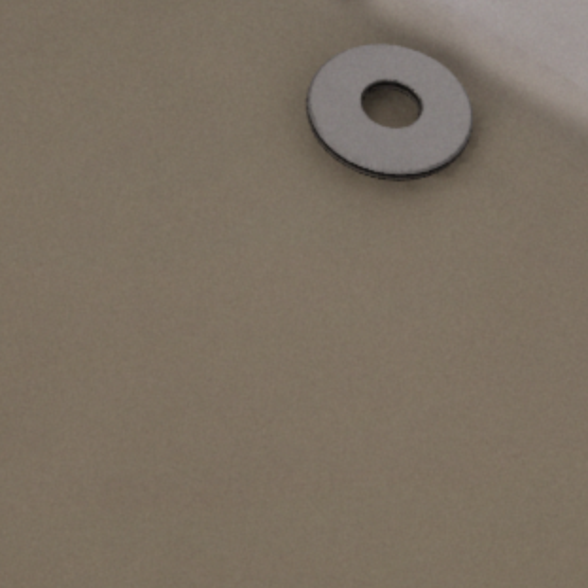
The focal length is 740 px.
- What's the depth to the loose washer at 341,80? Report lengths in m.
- 0.086 metres
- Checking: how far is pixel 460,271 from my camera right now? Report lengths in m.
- 0.078 metres
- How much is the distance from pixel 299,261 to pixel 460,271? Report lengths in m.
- 0.017 metres
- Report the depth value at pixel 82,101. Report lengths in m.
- 0.085 metres
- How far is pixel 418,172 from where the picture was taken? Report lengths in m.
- 0.081 metres
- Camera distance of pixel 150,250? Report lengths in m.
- 0.077 metres
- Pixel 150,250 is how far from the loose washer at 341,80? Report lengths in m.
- 0.031 metres
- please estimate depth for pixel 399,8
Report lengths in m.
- 0.095 metres
